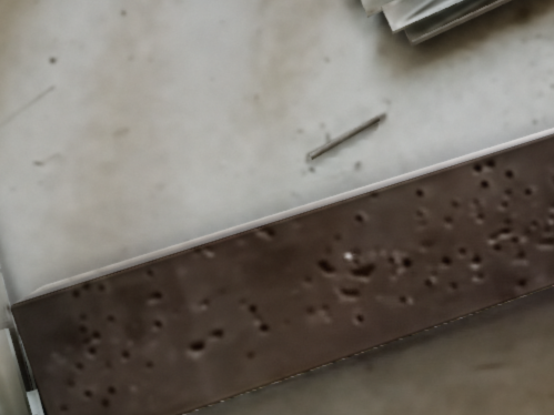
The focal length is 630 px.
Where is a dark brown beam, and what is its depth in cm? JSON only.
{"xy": [119, 336], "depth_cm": 24.1}
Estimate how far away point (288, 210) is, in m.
0.27
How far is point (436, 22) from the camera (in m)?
0.26
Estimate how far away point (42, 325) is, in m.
0.24
